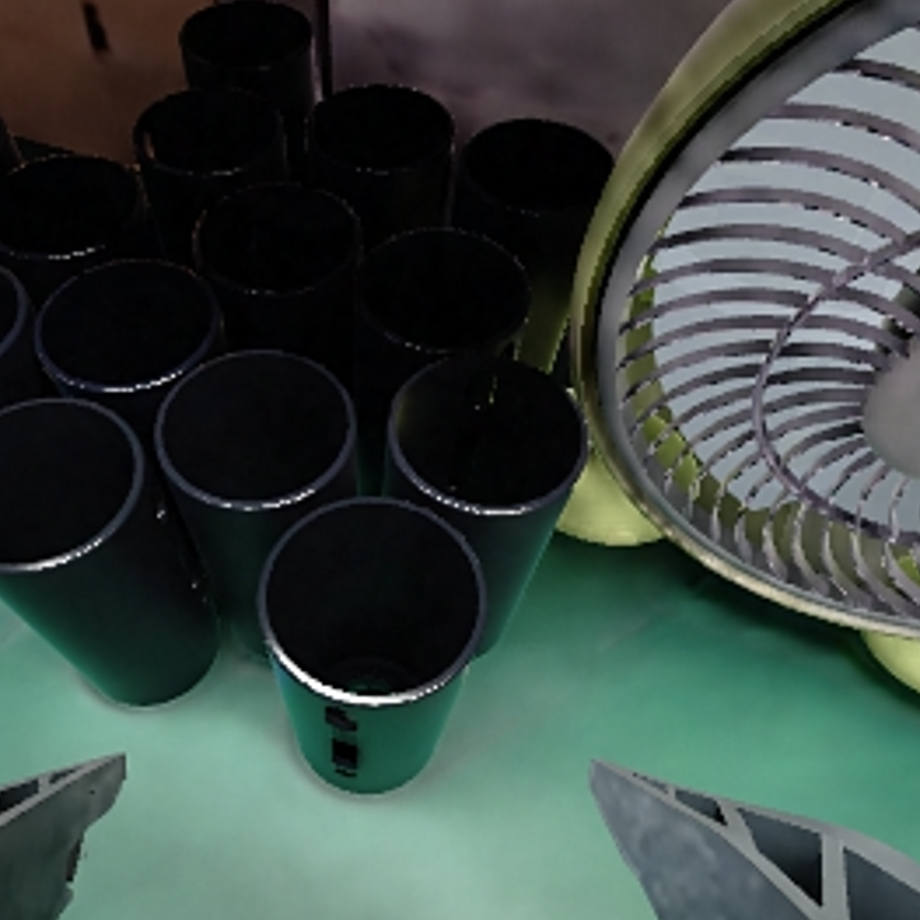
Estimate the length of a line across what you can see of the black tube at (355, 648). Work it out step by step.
Real size ≈ 5.0 cm
Endpoints: (276, 675), (489, 604)
Apparent size = √((489 − 276)² + (675 − 604)²) = 225 px
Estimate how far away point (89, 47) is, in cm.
35.9
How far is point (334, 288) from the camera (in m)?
0.208
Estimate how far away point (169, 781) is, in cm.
24.5
